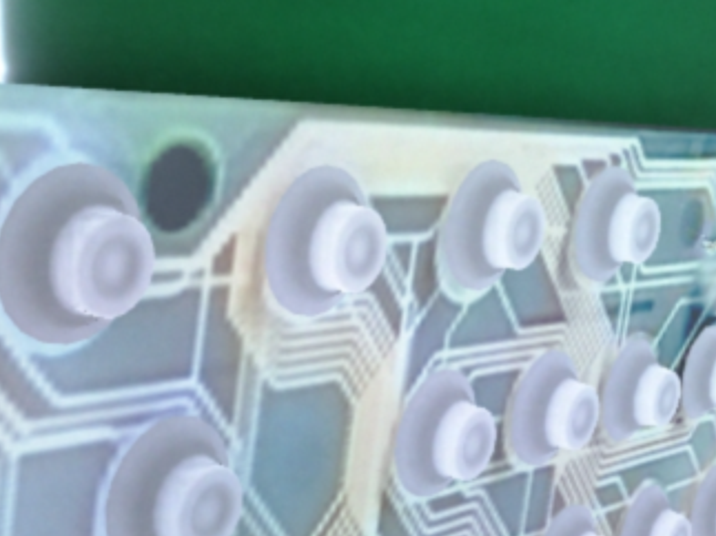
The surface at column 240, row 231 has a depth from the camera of 0.11 m.
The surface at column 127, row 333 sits 0.10 m from the camera.
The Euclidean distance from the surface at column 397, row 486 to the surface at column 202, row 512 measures 0.03 m.
